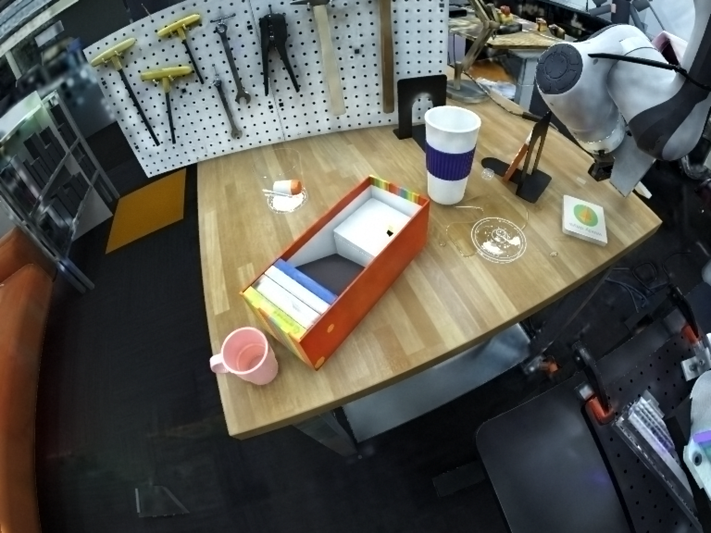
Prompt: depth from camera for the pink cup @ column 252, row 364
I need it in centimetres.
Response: About 39.3 cm.

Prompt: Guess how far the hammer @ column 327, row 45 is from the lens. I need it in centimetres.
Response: About 55.4 cm.

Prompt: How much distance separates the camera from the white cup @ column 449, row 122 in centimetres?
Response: About 51.4 cm.

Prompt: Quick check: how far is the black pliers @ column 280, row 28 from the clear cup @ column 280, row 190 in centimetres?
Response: About 34.6 cm.

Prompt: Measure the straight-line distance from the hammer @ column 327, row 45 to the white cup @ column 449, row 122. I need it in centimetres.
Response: About 29.2 cm.

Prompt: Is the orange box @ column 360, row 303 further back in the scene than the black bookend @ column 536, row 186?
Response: No.

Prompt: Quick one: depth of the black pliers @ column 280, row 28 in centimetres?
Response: About 53.0 cm.

